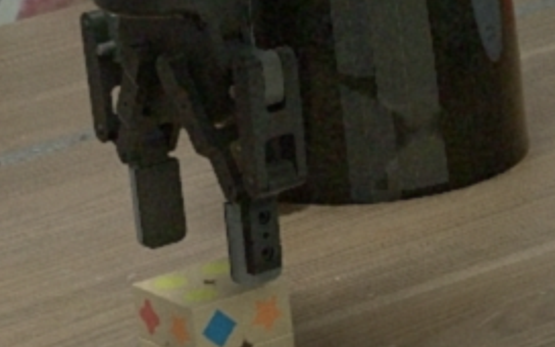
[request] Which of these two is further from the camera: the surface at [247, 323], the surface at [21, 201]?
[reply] The surface at [21, 201].
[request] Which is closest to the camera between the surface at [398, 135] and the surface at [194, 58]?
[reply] The surface at [194, 58].
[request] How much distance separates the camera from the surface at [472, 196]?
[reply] 1.72m.
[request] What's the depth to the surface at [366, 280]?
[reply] 1.61m.
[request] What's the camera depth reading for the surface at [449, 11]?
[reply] 1.71m.
